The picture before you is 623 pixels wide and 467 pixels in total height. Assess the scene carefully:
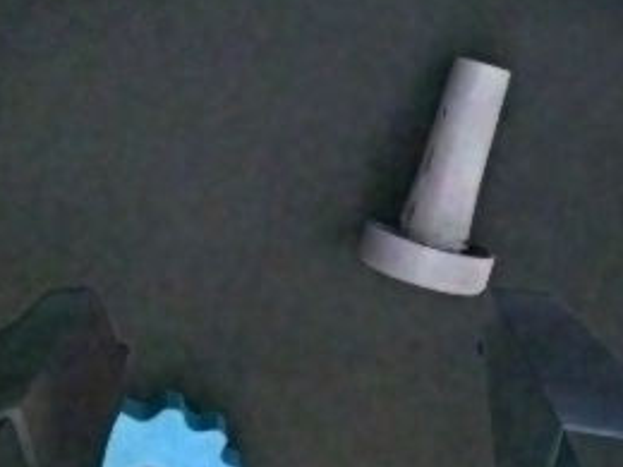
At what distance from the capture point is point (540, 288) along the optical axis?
285mm

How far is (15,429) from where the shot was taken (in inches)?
4.08

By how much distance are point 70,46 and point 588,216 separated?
0.477ft

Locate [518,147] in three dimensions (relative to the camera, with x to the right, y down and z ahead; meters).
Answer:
(0.056, -0.023, 0.264)

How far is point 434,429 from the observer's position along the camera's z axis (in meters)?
0.301

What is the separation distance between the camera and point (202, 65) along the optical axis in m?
0.241

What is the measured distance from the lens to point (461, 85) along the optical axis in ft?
0.785

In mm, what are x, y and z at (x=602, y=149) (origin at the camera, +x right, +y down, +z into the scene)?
(79, -23, 268)

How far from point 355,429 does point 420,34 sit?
0.120 meters

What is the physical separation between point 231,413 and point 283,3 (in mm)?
118

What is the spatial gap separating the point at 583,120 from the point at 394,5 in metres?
0.062

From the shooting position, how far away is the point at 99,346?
12.1cm

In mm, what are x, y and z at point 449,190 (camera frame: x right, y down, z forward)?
(34, -11, 242)

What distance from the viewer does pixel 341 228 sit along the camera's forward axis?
0.266 meters

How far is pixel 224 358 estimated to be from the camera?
0.913 ft

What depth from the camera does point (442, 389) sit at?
29.5 cm
